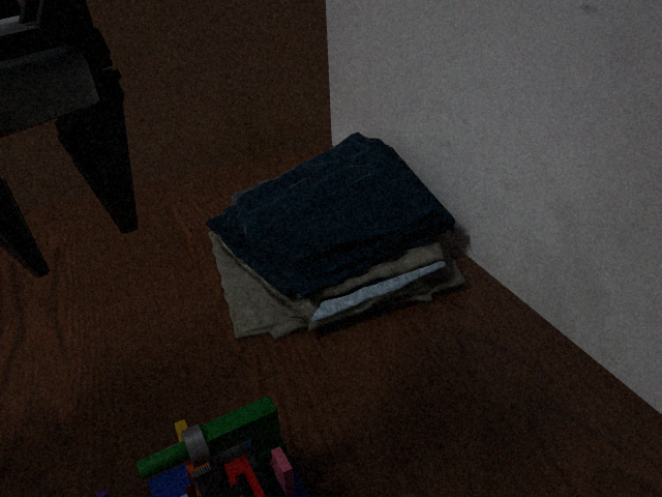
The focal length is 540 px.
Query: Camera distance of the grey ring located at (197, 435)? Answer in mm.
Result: 417 millimeters
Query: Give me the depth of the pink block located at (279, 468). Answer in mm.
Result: 432 millimeters
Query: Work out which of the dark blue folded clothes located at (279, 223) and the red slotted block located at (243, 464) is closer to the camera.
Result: the red slotted block
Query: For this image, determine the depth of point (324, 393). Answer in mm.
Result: 584 millimeters
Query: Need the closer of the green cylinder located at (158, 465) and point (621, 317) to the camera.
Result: the green cylinder located at (158, 465)
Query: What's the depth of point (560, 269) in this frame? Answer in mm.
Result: 623 millimeters
